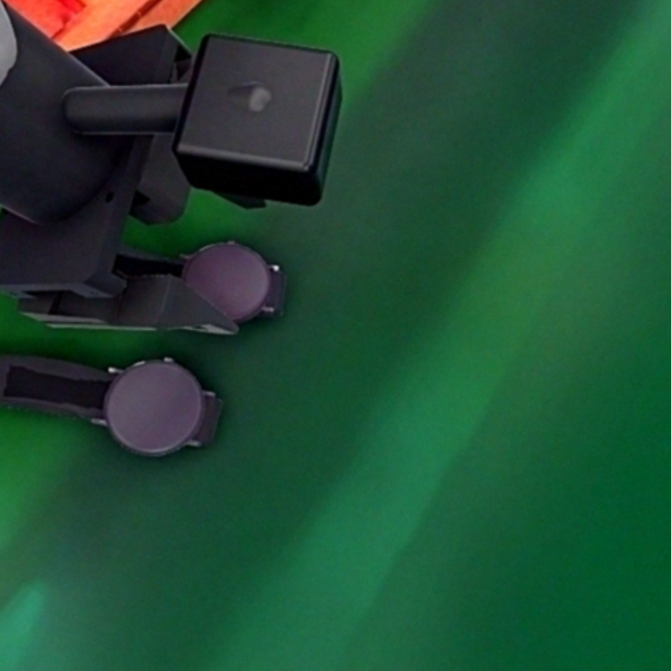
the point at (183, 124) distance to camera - 17.3 centimeters
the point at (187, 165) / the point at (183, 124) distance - 1.1 centimeters
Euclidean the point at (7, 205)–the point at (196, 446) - 13.7 centimeters
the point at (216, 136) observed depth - 17.1 centimeters
